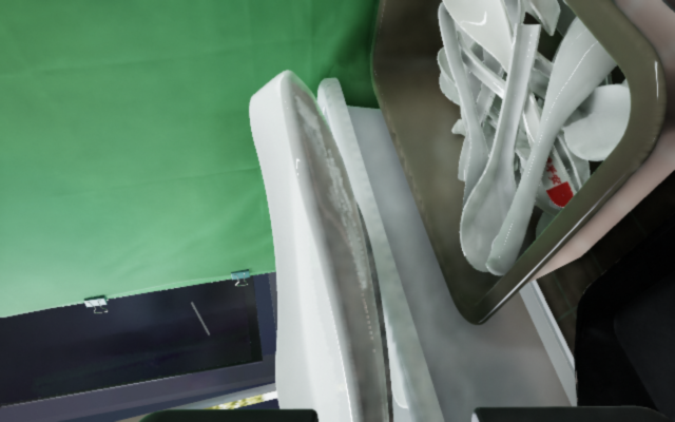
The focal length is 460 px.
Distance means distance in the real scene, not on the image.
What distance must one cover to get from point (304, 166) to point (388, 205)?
1.043 feet

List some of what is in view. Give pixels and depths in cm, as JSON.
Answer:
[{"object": "white plate", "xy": [313, 280], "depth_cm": 24.9}, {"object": "white spoon", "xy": [575, 53], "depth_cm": 24.8}]

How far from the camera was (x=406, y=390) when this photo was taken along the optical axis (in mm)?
304

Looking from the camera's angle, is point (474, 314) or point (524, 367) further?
point (524, 367)

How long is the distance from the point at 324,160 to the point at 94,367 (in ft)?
3.23

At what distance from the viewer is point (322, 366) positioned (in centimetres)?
25.2

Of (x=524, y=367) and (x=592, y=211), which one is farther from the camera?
(x=524, y=367)

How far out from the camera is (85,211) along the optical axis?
58.4 centimetres

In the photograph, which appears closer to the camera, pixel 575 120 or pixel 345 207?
pixel 345 207

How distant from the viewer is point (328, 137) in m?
0.12

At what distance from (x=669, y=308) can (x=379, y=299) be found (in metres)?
0.22

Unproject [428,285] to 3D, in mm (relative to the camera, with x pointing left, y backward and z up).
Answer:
(-74, -372, -61)

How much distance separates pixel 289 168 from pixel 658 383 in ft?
0.87

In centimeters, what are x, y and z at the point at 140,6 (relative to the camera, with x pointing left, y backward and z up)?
(16.8, -38.9, 17.4)

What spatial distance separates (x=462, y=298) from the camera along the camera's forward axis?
0.34 meters

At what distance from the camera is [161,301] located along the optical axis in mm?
989

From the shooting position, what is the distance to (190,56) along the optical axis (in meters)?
0.44

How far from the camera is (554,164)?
26.5 cm
